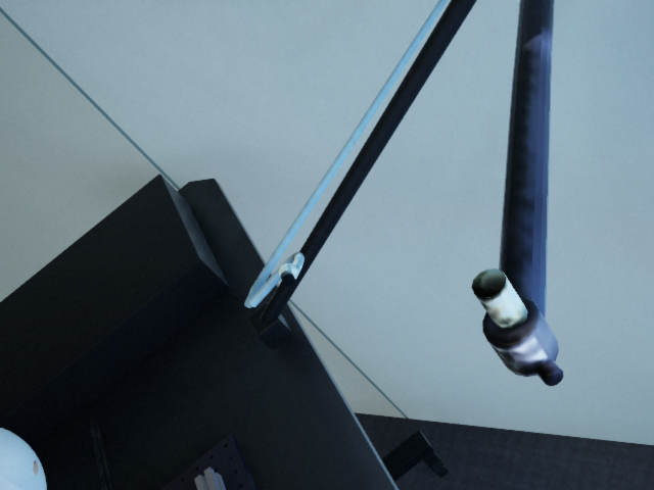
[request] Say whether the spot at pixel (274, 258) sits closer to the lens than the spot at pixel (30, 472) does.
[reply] yes
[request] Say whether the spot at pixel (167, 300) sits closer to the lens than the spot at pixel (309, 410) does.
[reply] no
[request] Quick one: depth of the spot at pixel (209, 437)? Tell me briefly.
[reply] Roughly 109.7 centimeters.
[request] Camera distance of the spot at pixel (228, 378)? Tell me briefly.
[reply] About 115.9 centimeters.
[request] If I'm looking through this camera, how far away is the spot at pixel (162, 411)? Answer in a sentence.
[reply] The spot at pixel (162, 411) sits about 119.0 centimeters away.
